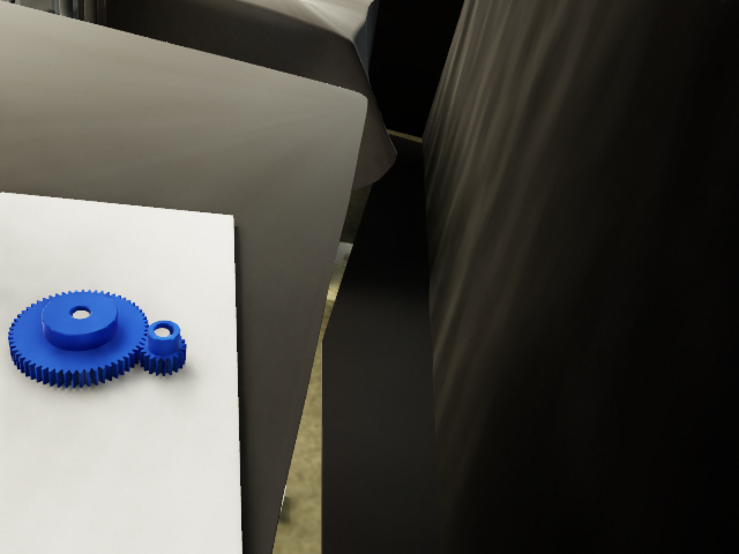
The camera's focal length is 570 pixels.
Query: What distance is there between the flat black panel @ [367, 320] and point [149, 389]? Tell me briefly.
Result: It comes to 145.2 centimeters.
Query: Can you measure point [283, 16] to point [333, 161]? Tell me briefly.
Result: 87.6 centimeters or so.
Query: Which is the more faraway one, the flat black panel @ [367, 320] or point [127, 473]? Tell me briefly.
Result: It's the flat black panel @ [367, 320].
